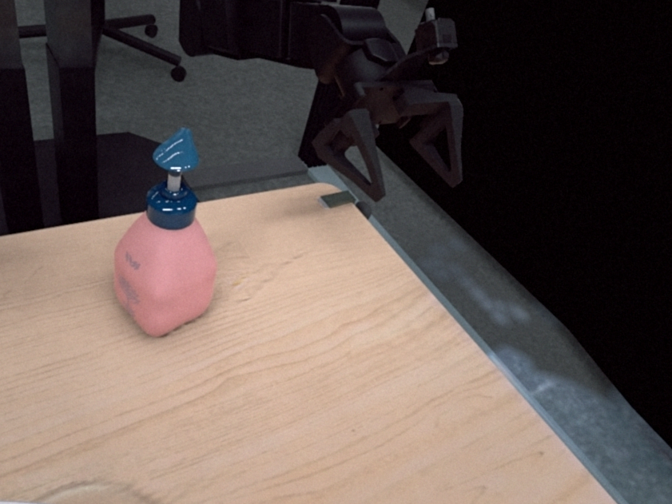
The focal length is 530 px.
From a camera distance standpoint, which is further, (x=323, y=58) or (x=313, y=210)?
(x=313, y=210)

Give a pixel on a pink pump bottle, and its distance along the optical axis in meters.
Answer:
(153, 265), 0.402 meters

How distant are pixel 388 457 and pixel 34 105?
5.557 ft

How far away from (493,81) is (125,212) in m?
1.060

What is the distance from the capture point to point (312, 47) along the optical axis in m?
0.538

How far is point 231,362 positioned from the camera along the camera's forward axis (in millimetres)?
461

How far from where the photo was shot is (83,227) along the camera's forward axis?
20.62 inches

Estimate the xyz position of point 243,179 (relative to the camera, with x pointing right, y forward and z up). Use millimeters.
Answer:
(-288, 1642, 225)

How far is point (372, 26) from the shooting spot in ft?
1.746

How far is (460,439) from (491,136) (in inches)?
49.00

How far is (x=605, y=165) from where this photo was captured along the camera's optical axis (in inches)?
52.13

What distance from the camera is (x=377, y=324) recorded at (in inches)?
21.33

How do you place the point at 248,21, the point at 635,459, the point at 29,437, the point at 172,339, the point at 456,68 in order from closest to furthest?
the point at 29,437 → the point at 172,339 → the point at 248,21 → the point at 635,459 → the point at 456,68

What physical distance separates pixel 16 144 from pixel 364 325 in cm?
62.5

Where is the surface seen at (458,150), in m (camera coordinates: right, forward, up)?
(0.120, 0.533, 0.100)

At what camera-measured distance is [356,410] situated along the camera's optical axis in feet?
1.515

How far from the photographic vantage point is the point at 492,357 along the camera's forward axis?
1387mm

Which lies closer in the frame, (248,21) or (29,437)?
(29,437)
